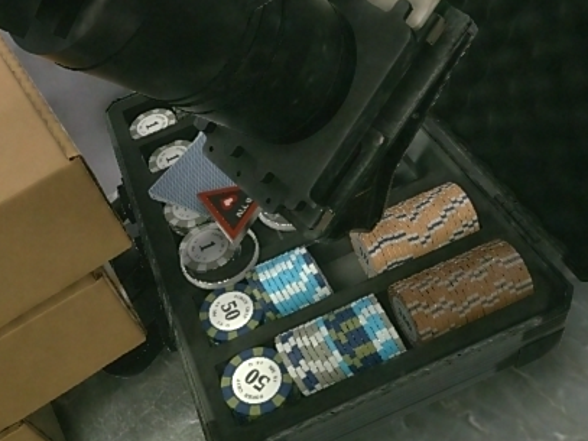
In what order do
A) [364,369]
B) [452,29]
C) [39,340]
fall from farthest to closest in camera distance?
[364,369], [39,340], [452,29]

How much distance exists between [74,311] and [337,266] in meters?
0.17

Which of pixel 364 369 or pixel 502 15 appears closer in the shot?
pixel 364 369

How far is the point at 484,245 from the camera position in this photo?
0.35 meters

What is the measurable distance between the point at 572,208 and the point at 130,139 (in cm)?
31.5

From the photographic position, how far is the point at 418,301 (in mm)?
326

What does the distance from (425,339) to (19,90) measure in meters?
0.24

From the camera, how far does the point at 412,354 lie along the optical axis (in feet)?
1.06

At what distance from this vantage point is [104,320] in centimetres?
31.6

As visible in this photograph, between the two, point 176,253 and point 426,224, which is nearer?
point 426,224

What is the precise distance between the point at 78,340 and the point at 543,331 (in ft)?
0.80

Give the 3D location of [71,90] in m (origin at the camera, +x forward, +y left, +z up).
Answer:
(0.498, 0.181, 0.105)

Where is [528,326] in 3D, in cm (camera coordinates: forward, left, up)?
(32.2, -11.9, -5.4)

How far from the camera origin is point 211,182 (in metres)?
0.43

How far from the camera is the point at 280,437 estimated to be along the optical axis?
304 millimetres

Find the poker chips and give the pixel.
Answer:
(254, 389)

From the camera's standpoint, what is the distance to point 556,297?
1.085ft

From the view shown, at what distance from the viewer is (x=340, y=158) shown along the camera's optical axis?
0.23 metres
